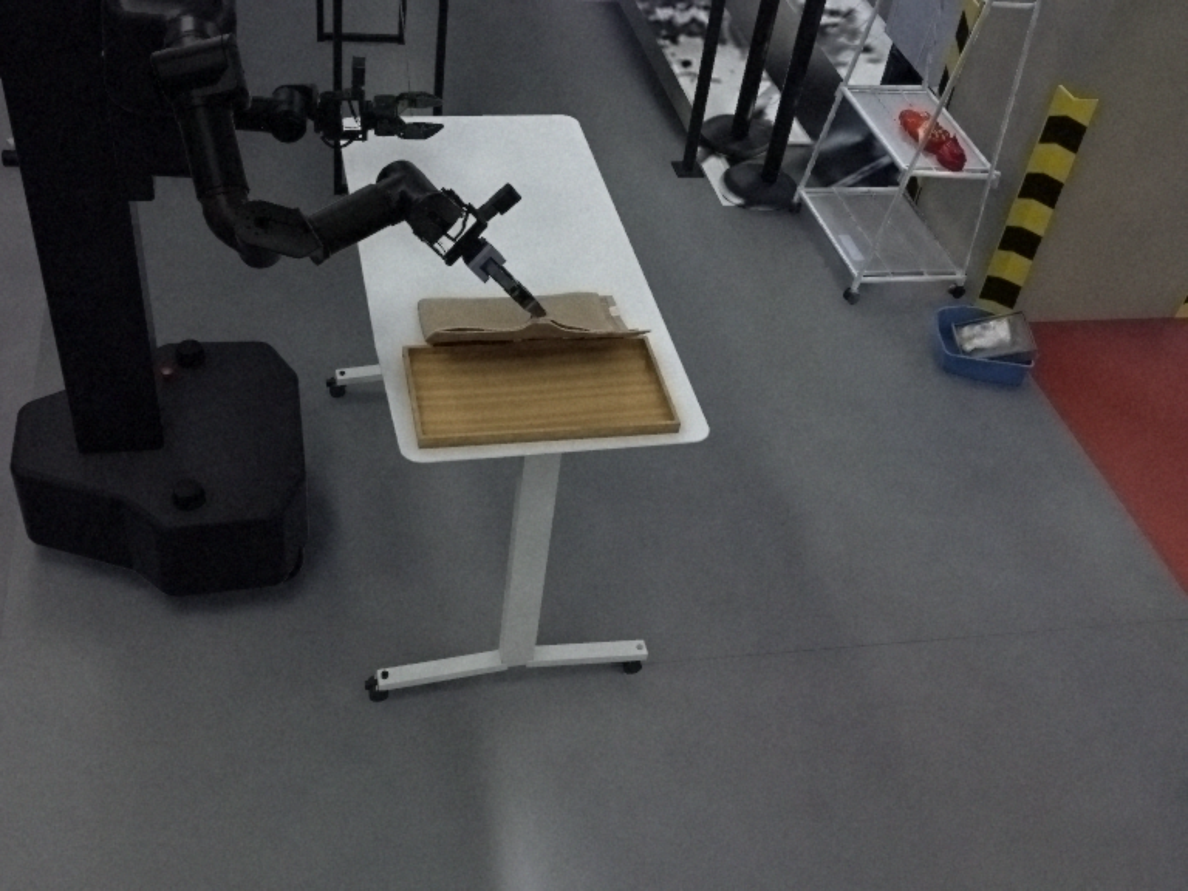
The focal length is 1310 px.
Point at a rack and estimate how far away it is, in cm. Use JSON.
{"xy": [885, 220], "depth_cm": 402.7}
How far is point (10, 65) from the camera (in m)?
2.237
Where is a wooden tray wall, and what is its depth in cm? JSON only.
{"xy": [410, 348], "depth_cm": 247.8}
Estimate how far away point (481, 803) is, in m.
2.696
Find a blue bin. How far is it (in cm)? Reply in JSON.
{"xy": [947, 355], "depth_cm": 395.8}
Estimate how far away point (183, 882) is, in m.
2.487
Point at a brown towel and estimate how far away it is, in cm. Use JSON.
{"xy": [568, 308], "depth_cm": 265.0}
